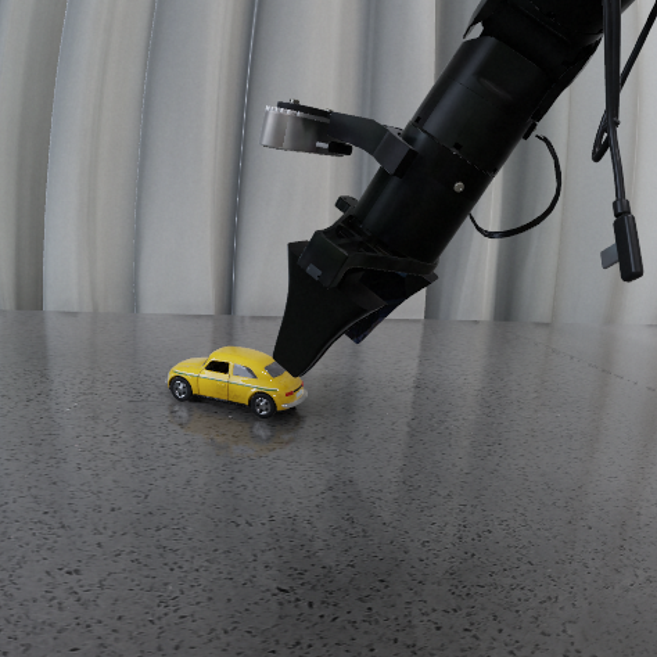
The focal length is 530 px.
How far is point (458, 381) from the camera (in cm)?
48.4
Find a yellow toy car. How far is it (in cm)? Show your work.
Position in the image: (214, 380)
Opposite edges: (174, 366), (307, 394)
Apparent span = √((307 − 174)² + (394 − 366)²) = 136 px
Physical span ≈ 10.0 cm
Distance = focal length × physical span ÷ apparent span = 530 × 10.0 ÷ 136 = 39.0 cm
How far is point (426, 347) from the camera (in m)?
0.614
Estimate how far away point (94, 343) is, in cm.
49.9
